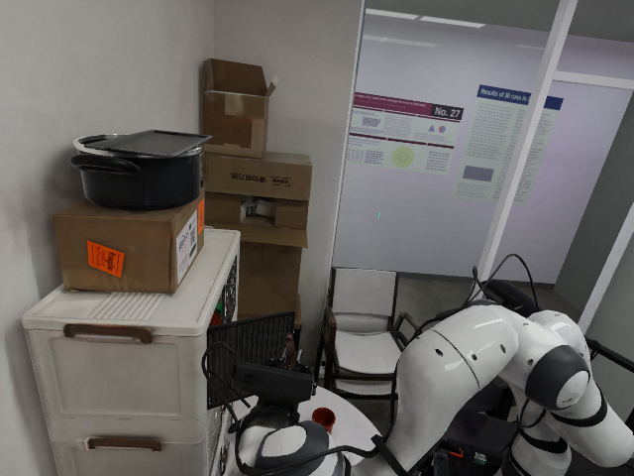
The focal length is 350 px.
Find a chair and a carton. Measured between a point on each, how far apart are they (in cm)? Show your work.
Chair: at (371, 284), depth ~ 233.1 cm
Carton: at (238, 92), depth ~ 176.8 cm
Gap in the image plane ~ 128.7 cm
Depth gap = 233.1 - 176.8 = 56.3 cm
Distance = sqrt(gap in the image plane**2 + depth gap**2) = sqrt(128.7**2 + 56.3**2) = 140.5 cm
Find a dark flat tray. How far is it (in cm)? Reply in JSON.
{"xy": [153, 139], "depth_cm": 75.5}
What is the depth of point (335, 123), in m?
1.955
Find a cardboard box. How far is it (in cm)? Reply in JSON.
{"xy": [89, 231], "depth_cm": 63.0}
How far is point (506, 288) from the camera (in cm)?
206.8
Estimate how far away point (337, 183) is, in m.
2.085
